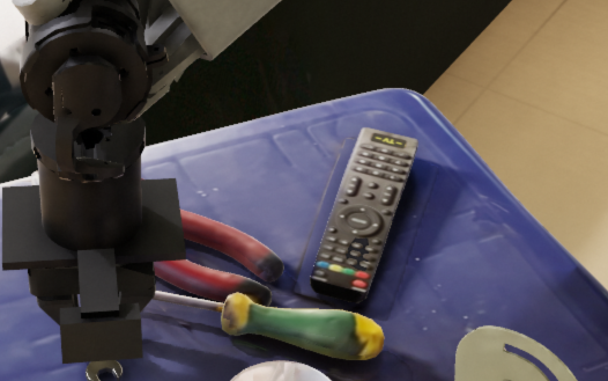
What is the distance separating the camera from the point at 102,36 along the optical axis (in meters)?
0.711

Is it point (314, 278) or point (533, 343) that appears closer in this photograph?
point (533, 343)

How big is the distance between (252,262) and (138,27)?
251 millimetres

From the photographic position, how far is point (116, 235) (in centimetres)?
80.4

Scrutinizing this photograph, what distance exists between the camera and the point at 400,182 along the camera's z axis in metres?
1.006

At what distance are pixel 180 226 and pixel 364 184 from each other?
20.9cm

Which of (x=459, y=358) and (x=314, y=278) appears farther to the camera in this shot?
(x=314, y=278)

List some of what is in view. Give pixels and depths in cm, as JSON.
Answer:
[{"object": "black tv remote", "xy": [383, 165], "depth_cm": 101.9}, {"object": "red handled pliers", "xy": [264, 256], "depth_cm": 93.8}]

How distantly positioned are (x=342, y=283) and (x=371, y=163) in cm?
12.4

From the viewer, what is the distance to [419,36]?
2.106 meters

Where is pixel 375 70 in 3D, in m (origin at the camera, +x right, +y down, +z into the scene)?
(0.098, -0.166, 1.999)

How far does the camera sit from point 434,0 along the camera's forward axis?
6.909 ft

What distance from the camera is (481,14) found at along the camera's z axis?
232.3 cm

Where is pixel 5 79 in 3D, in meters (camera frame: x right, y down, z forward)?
(-0.289, -0.107, 1.391)

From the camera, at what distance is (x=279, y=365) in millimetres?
835

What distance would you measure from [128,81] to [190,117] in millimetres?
846

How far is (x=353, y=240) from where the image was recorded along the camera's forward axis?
37.73 inches
